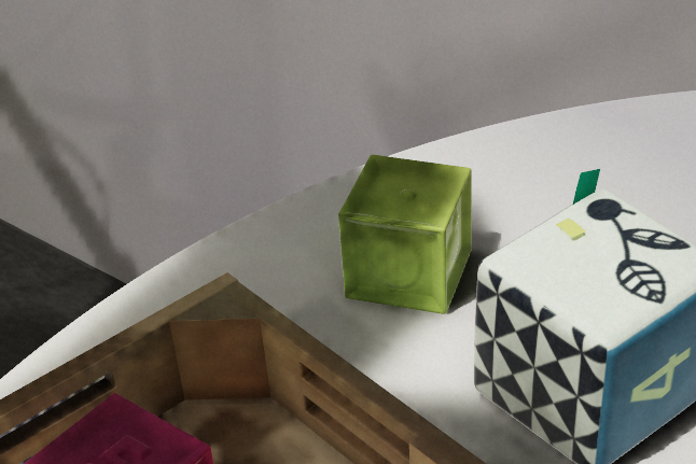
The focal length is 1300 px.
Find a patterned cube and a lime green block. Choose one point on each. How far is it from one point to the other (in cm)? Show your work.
Patterned cube: at (580, 342), depth ≈ 52.0 cm
Lime green block: at (421, 242), depth ≈ 62.5 cm
Difference in the image plane ≈ 7.8 cm
Depth difference = 62.5 − 52.0 = 10.5 cm
Total distance = √(difference in the image plane² + depth difference²) = √(7.8² + 10.5²) = 13.1 cm
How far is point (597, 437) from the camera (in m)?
0.545
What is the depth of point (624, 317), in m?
0.523
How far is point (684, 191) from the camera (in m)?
0.720
